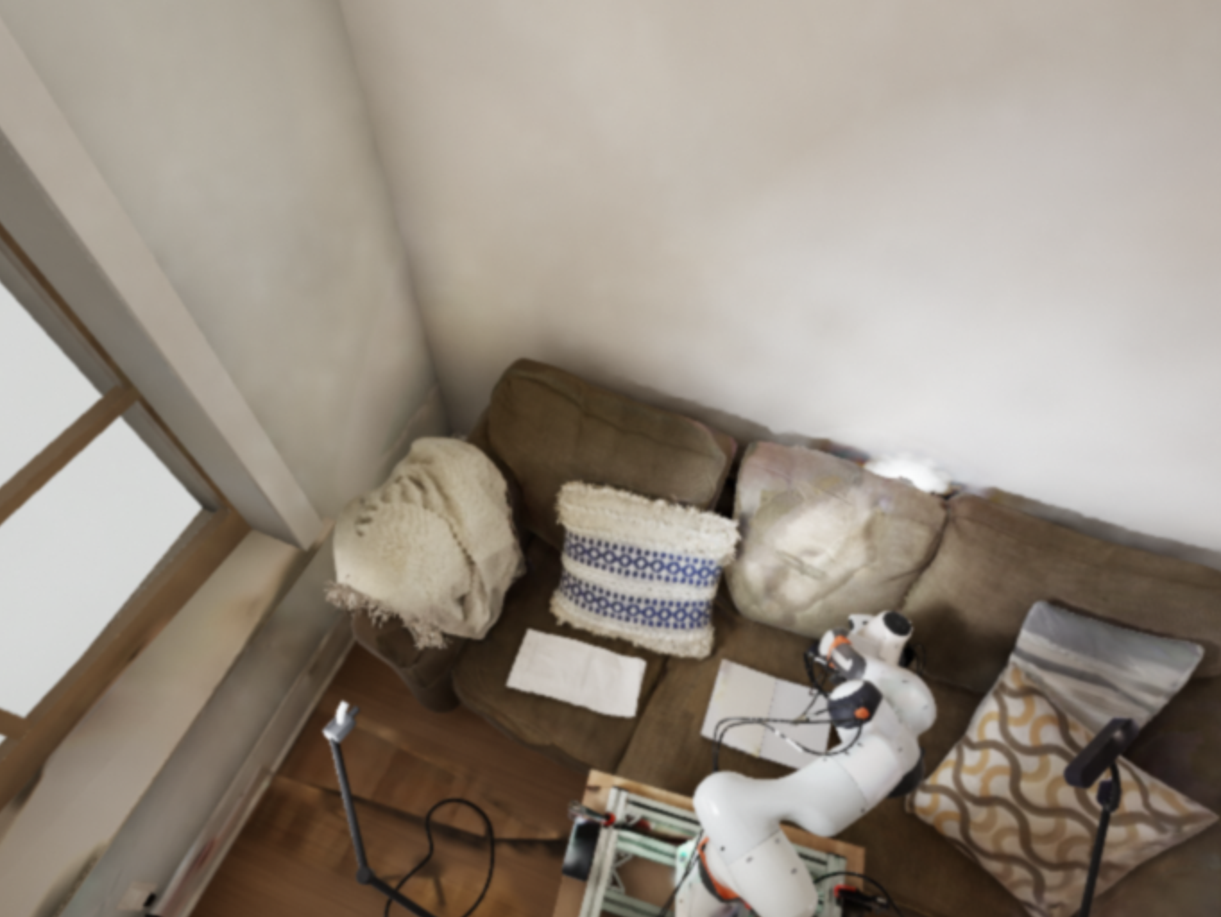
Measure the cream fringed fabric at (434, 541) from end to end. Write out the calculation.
Physical size ≈ 50.2 cm
Edges: (349, 500), (515, 581)
Size in the image = √((515 - 349)² + (581 - 500)²) = 185 px
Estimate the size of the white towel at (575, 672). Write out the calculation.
Physical size ≈ 34.3 cm
Edges: (517, 656), (638, 690)
Size in the image = √((638 - 517)² + (690 - 656)²) = 126 px
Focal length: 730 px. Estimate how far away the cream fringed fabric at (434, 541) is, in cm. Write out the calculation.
Depth = focal length · physical size / size in the image = 730 · 50.2 / 185 = 198.1 cm
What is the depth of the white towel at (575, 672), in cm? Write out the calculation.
Depth = focal length · physical size / size in the image = 730 · 34.3 / 126 = 198.7 cm
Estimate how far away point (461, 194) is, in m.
1.818
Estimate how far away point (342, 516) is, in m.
1.958
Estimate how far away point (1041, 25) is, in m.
1.111
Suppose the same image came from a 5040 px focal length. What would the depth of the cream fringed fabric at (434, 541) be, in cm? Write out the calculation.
Depth = focal length · physical size / size in the image = 5040 · 50.2 / 185 = 1367.6 cm
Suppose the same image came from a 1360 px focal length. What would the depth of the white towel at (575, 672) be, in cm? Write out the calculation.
Depth = focal length · physical size / size in the image = 1360 · 34.3 / 126 = 370.2 cm
